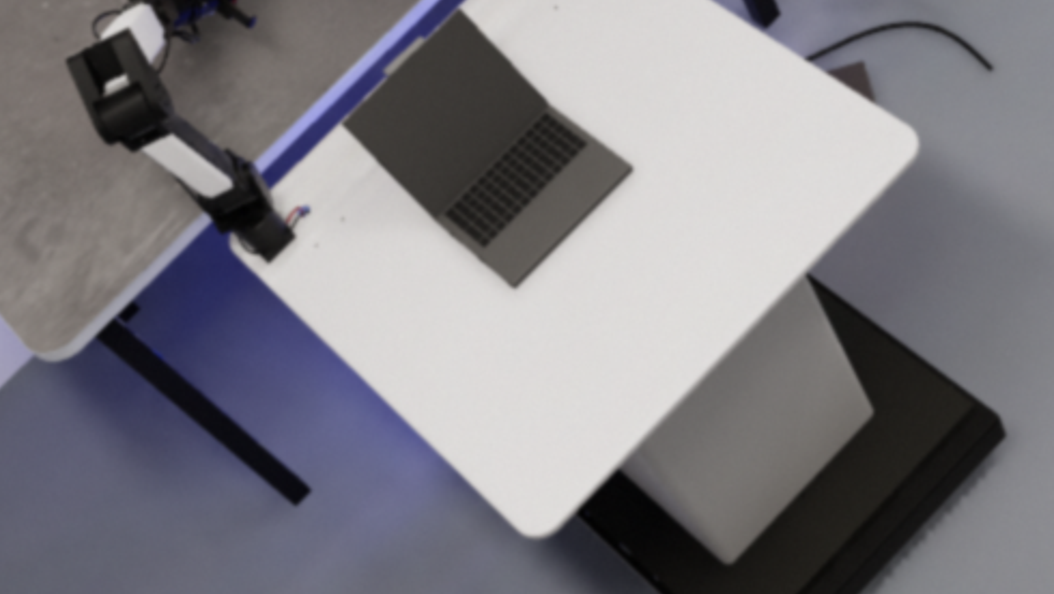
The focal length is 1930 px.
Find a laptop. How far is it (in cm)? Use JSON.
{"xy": [457, 143], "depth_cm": 255.3}
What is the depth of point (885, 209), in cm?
320.8
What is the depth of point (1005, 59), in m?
3.271
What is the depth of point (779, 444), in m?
2.720
